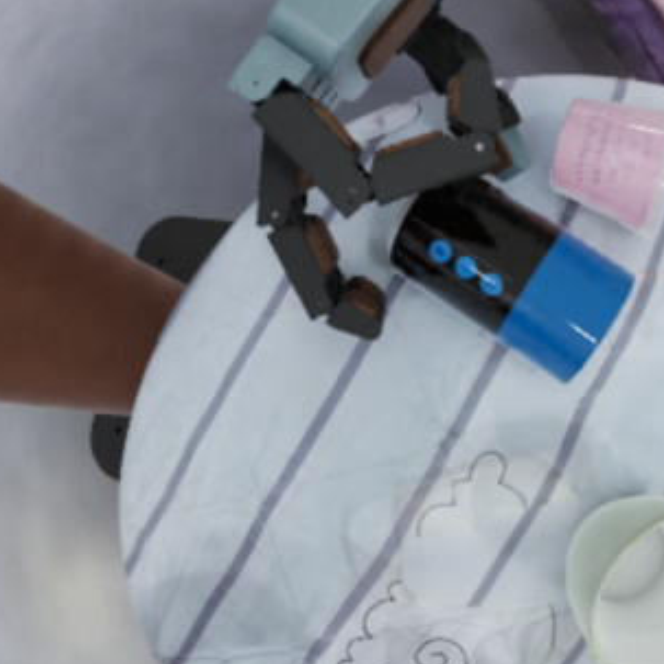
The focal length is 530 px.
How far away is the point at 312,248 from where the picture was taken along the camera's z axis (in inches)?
9.49

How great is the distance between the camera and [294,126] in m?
0.175

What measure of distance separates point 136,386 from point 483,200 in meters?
0.340

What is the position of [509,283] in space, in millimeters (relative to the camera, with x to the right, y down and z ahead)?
(80, -21, 230)

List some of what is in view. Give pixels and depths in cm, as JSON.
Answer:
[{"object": "pale green cup", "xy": [601, 553], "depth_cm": 17.7}, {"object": "pink cup", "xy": [608, 154], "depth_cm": 23.2}]

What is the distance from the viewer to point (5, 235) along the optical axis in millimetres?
281

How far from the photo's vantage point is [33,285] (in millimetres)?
304

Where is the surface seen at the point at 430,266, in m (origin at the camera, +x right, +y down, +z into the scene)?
(0.047, -0.031, 0.250)

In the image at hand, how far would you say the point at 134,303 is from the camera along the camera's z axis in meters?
0.418

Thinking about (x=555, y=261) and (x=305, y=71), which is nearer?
(x=305, y=71)

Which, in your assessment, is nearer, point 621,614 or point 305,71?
point 305,71

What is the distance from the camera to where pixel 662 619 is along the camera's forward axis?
0.200m

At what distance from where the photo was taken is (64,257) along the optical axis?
337mm

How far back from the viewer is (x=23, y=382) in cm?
32.9

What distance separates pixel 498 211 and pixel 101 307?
0.945 ft

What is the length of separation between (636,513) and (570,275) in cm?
10.8

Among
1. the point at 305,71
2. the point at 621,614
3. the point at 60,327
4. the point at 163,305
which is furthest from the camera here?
the point at 163,305

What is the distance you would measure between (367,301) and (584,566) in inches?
6.13
